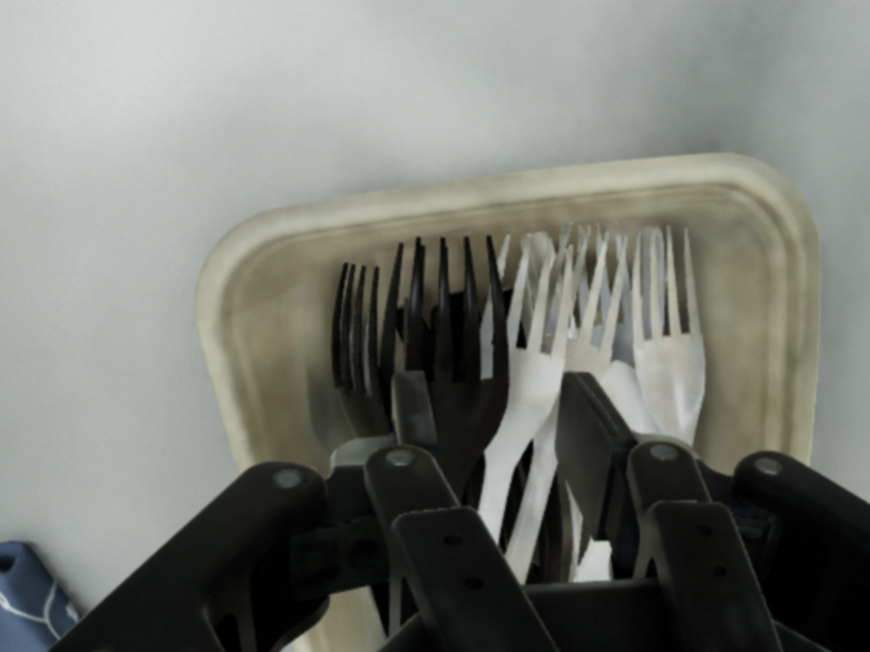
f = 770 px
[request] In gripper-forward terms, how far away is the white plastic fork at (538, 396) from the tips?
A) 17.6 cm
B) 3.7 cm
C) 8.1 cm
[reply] B
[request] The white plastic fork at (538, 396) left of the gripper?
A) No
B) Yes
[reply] A
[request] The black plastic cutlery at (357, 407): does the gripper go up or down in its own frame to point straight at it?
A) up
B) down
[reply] B
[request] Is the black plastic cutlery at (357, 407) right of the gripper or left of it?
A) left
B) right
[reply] A
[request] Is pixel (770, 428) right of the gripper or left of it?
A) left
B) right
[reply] B
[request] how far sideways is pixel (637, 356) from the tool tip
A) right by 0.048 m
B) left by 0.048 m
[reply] A
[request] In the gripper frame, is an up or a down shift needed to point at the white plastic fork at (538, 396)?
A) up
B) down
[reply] B
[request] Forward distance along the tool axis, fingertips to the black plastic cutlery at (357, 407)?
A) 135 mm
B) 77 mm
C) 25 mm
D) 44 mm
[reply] D
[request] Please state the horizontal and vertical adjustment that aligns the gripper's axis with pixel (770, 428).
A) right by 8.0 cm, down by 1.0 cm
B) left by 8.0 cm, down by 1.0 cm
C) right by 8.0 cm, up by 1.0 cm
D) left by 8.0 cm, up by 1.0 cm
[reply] A
